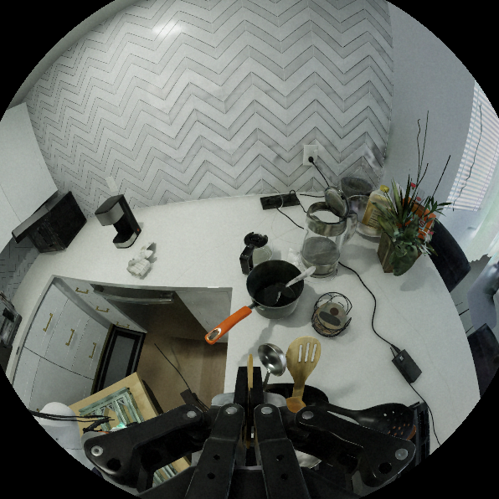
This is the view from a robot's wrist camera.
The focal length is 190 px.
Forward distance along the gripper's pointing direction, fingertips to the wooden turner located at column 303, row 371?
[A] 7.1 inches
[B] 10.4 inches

A

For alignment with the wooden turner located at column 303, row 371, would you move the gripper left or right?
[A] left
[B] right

B

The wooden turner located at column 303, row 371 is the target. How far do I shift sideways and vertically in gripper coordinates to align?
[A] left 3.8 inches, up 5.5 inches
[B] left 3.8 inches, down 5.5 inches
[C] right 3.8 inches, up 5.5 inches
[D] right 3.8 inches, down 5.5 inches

D

